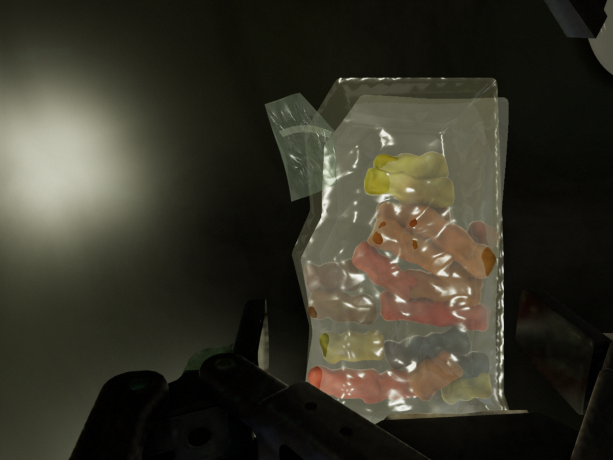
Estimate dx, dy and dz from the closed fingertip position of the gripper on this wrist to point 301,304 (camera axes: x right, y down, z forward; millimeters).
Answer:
(-31, 5, 33)

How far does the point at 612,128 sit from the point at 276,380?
0.651 ft

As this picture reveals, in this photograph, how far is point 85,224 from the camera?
203 mm

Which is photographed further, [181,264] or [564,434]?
[181,264]

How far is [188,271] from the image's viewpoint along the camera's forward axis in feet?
0.662

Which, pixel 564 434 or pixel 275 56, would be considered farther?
pixel 275 56

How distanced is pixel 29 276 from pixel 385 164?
6.33 inches

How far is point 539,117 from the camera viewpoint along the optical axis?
0.688 ft

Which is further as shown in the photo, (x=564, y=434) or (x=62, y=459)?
(x=62, y=459)

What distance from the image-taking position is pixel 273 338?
0.200 meters

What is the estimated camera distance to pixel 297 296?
0.660ft

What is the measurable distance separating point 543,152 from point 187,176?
0.529 feet

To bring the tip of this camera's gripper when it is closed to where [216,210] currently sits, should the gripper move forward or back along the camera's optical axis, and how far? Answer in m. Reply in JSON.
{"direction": "forward", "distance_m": 0.036}

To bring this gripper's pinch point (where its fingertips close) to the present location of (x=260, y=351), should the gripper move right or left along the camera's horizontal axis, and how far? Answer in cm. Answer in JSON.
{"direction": "left", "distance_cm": 4.1}

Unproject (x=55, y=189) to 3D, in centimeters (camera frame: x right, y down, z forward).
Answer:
(-11.2, -1.8, 20.5)

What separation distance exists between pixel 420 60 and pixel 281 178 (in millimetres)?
85

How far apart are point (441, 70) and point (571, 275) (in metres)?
0.109

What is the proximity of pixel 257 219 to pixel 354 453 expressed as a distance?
0.459 feet

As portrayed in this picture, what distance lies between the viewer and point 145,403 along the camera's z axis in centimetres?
9.5

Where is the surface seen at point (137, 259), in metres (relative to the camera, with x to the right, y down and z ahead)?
(-0.074, 0.013, 0.202)

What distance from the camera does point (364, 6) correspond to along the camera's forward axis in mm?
214

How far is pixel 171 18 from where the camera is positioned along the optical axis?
0.696 feet

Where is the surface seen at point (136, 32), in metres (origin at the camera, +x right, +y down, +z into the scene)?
(-0.078, -0.091, 0.212)

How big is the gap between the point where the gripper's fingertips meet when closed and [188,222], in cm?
9.4

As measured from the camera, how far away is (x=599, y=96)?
0.211 meters
